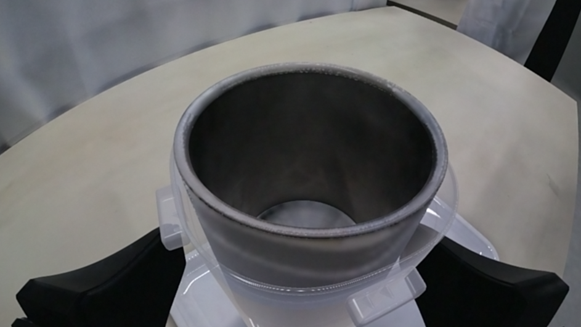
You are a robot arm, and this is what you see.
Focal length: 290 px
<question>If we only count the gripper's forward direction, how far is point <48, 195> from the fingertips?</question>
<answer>Approximately 6.1 inches.</answer>
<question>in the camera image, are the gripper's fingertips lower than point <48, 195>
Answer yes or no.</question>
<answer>Yes.</answer>
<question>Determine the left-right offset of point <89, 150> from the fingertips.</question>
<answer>10.8 inches left.</answer>
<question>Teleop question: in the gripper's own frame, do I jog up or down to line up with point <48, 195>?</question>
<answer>Down.</answer>
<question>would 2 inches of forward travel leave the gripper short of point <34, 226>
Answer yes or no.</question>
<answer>Yes.</answer>
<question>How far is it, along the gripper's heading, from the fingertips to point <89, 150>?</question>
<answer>Approximately 8.9 inches.</answer>
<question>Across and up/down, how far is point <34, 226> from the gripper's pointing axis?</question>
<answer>11.9 inches left and 2.5 inches down.</answer>
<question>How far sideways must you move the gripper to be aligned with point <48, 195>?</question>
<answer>12.0 inches left.</answer>
